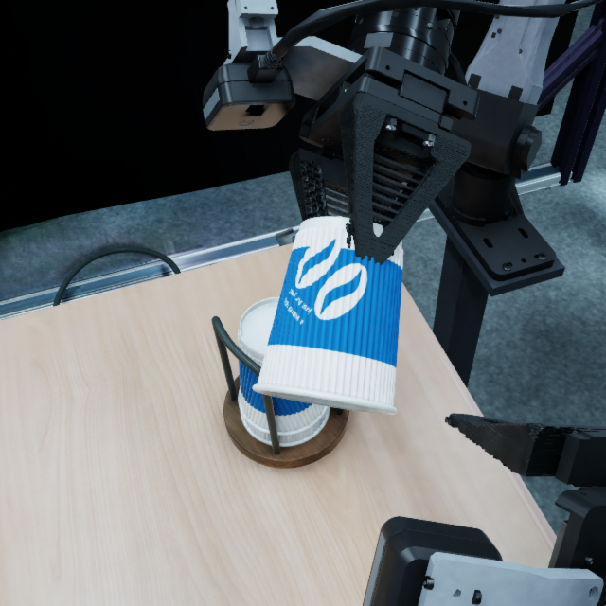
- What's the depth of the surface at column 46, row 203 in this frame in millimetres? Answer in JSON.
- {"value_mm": 1649}
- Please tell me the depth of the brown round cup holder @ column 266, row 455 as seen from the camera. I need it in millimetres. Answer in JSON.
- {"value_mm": 579}
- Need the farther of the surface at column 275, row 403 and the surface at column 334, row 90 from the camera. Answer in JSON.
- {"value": "surface at column 275, row 403"}
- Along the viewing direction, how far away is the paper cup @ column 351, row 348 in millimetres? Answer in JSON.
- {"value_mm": 346}
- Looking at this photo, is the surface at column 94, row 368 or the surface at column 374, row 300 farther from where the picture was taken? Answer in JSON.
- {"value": "surface at column 94, row 368"}
